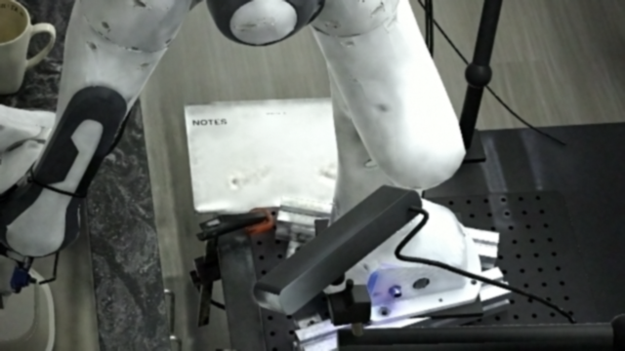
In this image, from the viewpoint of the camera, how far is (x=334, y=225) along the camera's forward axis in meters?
1.501

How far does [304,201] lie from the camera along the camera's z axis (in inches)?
91.21

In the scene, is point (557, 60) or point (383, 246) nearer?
point (383, 246)

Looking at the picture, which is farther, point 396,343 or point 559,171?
point 559,171

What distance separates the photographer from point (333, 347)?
7.094ft

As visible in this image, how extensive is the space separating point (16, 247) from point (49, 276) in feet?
1.366

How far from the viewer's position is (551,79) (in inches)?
143.14

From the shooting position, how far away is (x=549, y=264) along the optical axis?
7.645ft

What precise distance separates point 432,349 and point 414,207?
0.451 ft

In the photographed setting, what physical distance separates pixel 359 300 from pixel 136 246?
72.7cm

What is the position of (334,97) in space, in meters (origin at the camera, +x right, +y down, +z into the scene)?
(0.026, -0.094, 2.030)

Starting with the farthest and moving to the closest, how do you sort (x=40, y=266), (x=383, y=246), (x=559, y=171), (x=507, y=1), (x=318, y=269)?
1. (x=507, y=1)
2. (x=559, y=171)
3. (x=40, y=266)
4. (x=383, y=246)
5. (x=318, y=269)

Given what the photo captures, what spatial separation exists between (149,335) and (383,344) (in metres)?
0.601

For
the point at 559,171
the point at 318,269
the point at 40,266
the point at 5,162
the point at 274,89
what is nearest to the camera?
the point at 318,269

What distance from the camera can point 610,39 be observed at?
3.732 metres

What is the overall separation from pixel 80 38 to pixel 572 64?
206.8 cm

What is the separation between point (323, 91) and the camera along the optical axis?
3.558 metres

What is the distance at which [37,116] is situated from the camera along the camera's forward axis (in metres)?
1.940

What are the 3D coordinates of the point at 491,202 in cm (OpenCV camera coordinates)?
(25.5, 3.8, 239.6)

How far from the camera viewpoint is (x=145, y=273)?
213.5cm

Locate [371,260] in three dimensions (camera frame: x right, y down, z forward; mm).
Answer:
(75, 108, 2138)

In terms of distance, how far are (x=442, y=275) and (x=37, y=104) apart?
60.2 cm

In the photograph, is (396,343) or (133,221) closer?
(396,343)
